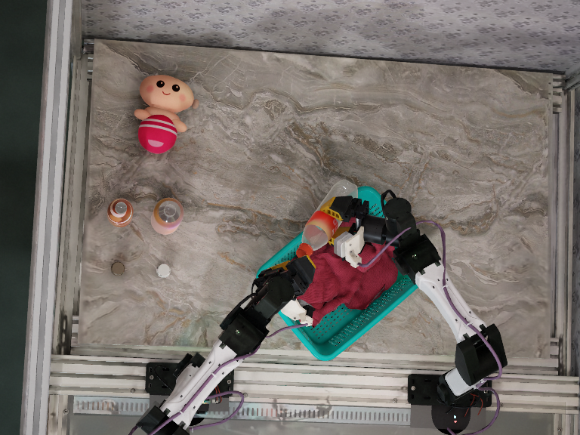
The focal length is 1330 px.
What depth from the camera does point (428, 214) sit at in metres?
3.163

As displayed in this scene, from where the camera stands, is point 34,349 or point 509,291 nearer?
point 34,349

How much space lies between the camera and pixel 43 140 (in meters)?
2.127

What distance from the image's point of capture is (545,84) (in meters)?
3.246

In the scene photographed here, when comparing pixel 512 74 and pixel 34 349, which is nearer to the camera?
pixel 34 349

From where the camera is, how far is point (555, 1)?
8.868 ft

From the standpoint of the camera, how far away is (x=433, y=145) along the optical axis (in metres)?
3.185

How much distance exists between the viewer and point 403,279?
10.182 ft

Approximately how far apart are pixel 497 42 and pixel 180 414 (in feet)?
3.709

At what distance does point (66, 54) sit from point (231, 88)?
1.078 meters

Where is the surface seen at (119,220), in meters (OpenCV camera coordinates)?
(-0.377, 0.008, 2.942)

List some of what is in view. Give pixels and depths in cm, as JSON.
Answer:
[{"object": "clear bottle", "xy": [322, 222], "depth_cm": 284.9}, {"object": "orange-brown bottle", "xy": [123, 211], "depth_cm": 290.2}, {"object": "plush doll", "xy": [162, 106], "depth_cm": 303.5}, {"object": "drink bottle", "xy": [168, 223], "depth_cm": 289.5}]

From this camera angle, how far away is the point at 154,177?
10.096 ft

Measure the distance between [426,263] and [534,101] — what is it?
2.216ft

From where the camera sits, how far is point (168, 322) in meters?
3.042

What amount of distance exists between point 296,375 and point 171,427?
19.35 inches

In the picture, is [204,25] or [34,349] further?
[204,25]

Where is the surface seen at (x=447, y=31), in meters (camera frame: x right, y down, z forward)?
(0.350, -0.414, 2.952)
